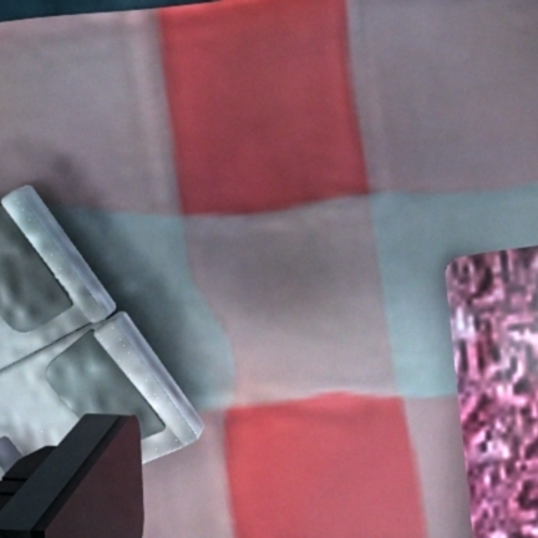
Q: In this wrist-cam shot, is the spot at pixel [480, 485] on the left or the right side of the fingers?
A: right
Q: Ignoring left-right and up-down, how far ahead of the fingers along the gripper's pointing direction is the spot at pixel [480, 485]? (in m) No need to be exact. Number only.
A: 0.05
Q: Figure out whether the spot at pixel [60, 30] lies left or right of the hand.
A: left
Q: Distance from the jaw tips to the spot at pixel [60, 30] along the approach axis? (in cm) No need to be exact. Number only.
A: 6
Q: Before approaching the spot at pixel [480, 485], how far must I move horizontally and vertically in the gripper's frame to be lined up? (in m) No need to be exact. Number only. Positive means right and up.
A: (0.01, -0.03)
